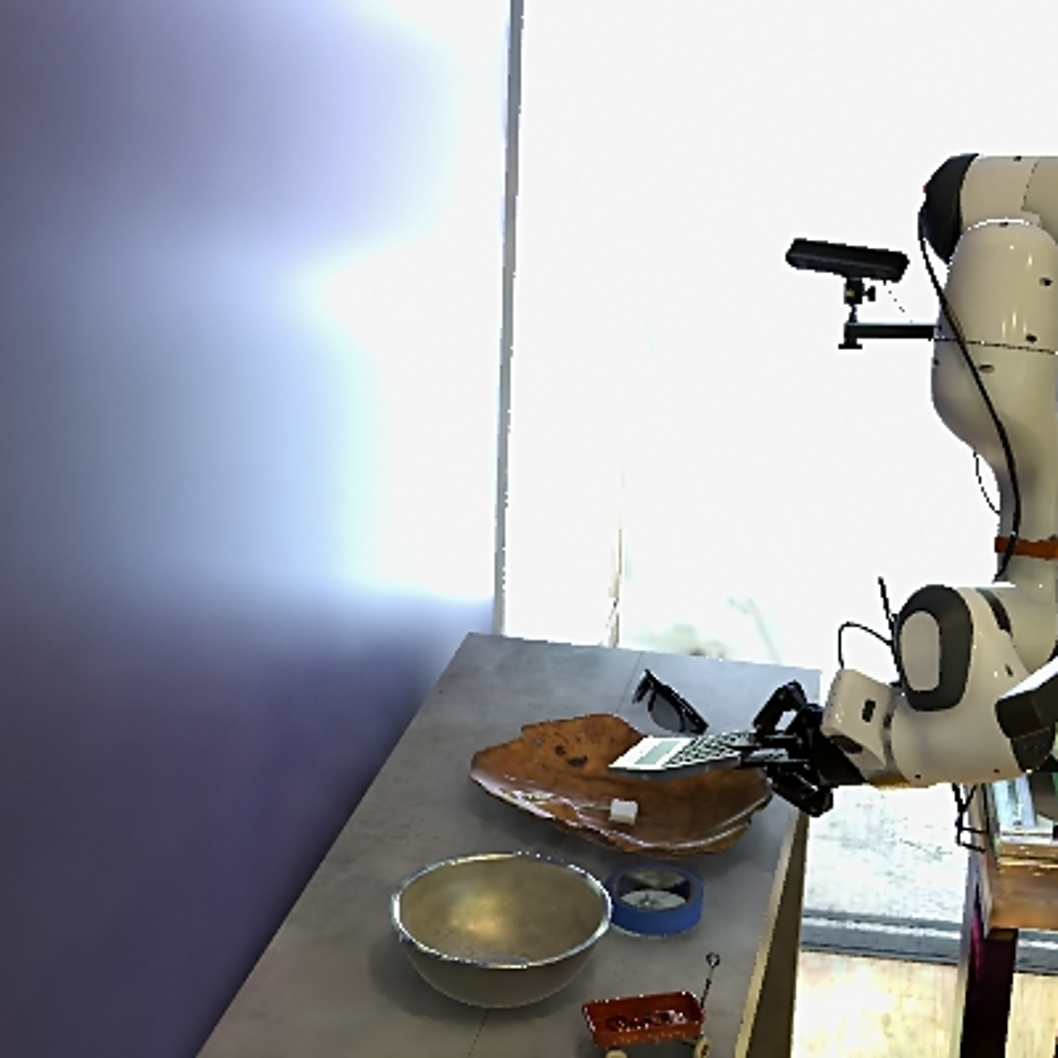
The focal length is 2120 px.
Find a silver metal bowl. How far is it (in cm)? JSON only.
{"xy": [514, 905], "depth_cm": 197.9}
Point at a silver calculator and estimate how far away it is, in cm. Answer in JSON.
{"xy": [681, 763], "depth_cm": 207.6}
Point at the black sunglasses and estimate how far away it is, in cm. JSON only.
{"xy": [670, 702], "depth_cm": 241.1}
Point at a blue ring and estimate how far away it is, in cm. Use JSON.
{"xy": [689, 884], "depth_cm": 203.5}
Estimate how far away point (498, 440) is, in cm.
289.9
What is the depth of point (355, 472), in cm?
214.7
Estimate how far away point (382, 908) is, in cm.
202.5
